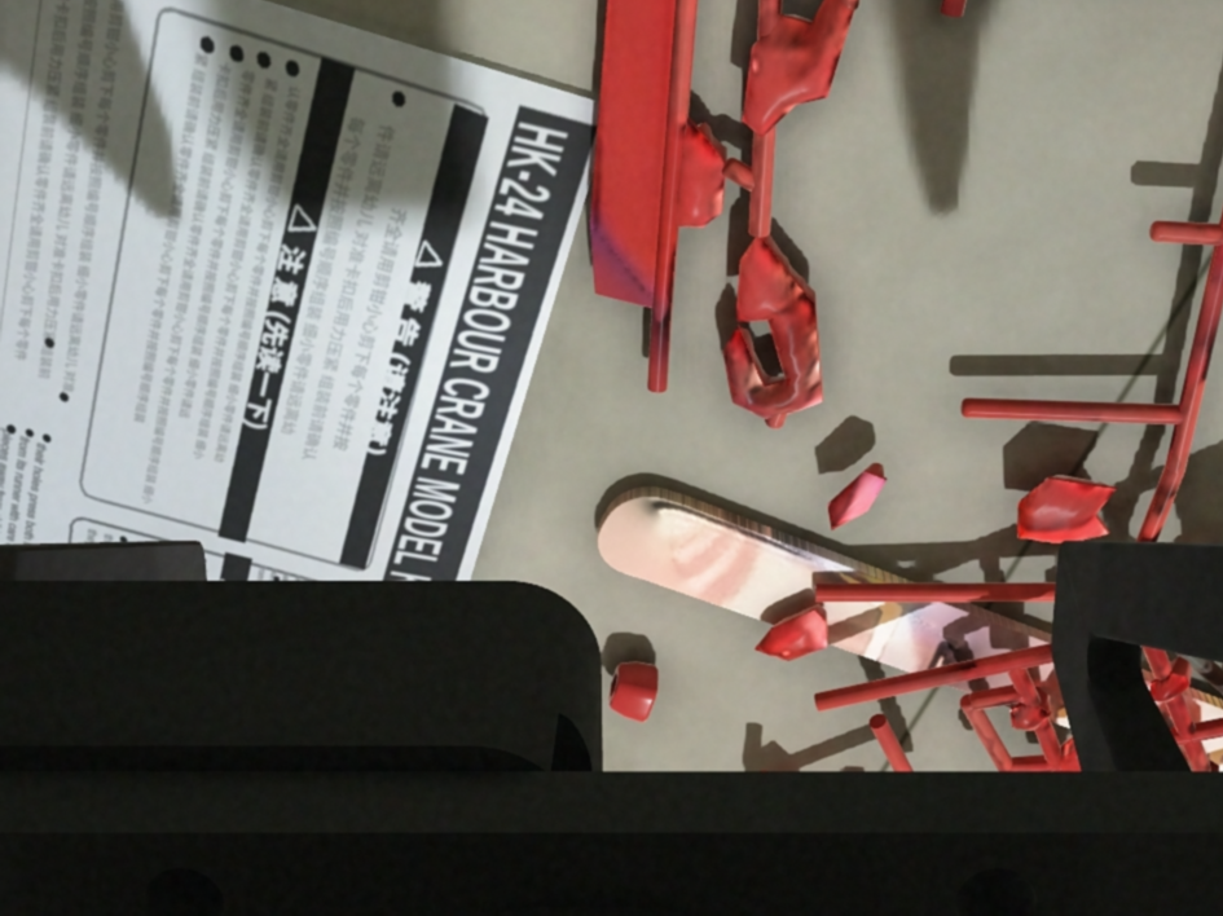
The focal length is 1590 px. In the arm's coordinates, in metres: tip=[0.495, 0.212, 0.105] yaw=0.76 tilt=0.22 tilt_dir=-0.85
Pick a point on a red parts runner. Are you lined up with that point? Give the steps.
Red parts runner: at (628, 234)
Spot straight below the gripper: (639, 393)
Error right in the picture: about -0.001 m
Error up in the picture: about 0.027 m
Picture right, in the arm's axes = (cos(yaw), sin(yaw)) = (cos(0.76), sin(0.76)) = (0.725, 0.689)
Picture up, in the arm's axes = (-sin(yaw), cos(yaw)) = (-0.689, 0.725)
Move = error right * picture right + error up * picture up = -0.001 * (0.725, 0.689) + 0.027 * (-0.689, 0.725) = (-0.019, 0.019) m
New position = tip + move = (0.495, 0.212) + (-0.019, 0.019) = (0.476, 0.231) m
Length of the move = sqrt((-0.019)^2 + 0.019^2) = 0.027 m
Lined up (within 0.02 m)? 0.027 >= 0.02, so no
